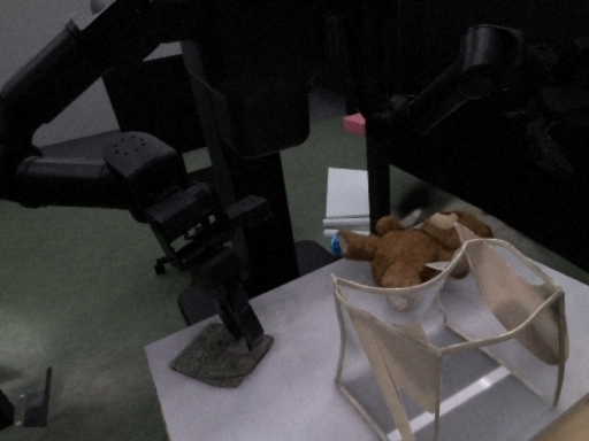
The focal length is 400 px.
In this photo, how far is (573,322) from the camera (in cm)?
72.0

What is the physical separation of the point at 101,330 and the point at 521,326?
178.6 cm

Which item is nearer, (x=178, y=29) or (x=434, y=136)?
(x=178, y=29)

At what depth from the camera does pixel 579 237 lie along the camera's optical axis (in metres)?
1.452

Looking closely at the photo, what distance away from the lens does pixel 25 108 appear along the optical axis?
0.626 meters

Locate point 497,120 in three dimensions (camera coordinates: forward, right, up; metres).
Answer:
(1.625, 0.818, 0.405)

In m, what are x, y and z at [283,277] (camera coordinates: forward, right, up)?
(1.245, -0.034, -0.176)

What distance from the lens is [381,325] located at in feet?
1.617

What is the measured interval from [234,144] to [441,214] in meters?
0.465

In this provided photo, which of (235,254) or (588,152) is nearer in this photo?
(235,254)

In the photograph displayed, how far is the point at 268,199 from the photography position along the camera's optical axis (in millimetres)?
1109

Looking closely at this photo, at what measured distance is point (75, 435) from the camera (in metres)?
1.358

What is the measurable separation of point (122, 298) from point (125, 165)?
1.646 meters

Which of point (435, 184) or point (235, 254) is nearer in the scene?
point (235, 254)

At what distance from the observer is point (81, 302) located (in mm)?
1995

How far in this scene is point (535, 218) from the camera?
159.9cm

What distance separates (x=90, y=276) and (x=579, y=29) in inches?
93.25
